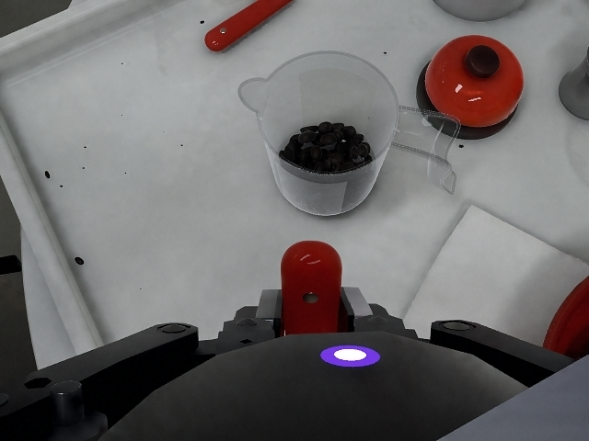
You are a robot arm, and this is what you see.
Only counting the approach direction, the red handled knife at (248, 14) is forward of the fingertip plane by 29.6 cm.
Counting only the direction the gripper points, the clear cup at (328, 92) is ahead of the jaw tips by 22.1 cm.
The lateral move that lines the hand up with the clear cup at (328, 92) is 1.6 cm right.
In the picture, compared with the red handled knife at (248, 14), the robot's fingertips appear lower.
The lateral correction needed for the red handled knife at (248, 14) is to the left.
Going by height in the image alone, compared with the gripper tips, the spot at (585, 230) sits higher.
